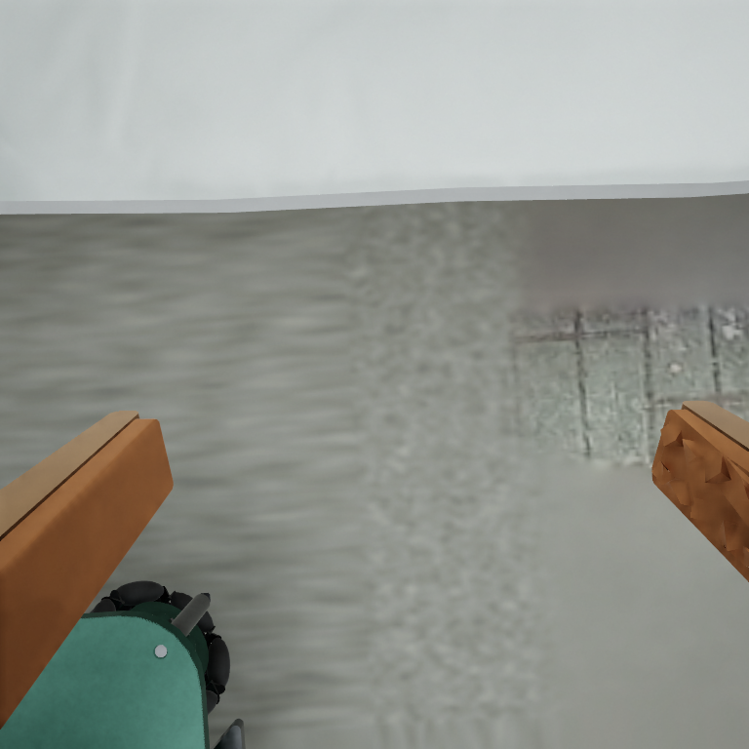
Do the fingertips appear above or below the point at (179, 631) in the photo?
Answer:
The fingertips appear above the point at (179, 631) in the photo.
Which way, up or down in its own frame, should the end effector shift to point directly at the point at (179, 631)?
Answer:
To aim directly at the point at (179, 631), the end effector must shift, in its own frame, down.
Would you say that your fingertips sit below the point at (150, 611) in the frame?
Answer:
No.
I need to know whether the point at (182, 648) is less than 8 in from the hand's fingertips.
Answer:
no
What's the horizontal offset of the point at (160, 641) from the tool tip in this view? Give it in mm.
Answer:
In the left-right direction, the point at (160, 641) is displaced from the claw by 199 mm to the left.
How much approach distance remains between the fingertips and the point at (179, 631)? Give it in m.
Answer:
In the pointing direction, the distance still to close between the jaws and the point at (179, 631) is 0.228 m.
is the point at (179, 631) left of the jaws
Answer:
yes
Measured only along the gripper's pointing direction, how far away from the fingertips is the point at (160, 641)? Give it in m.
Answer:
Along where the gripper points, the separation between its tips and the point at (160, 641) is 0.218 m.
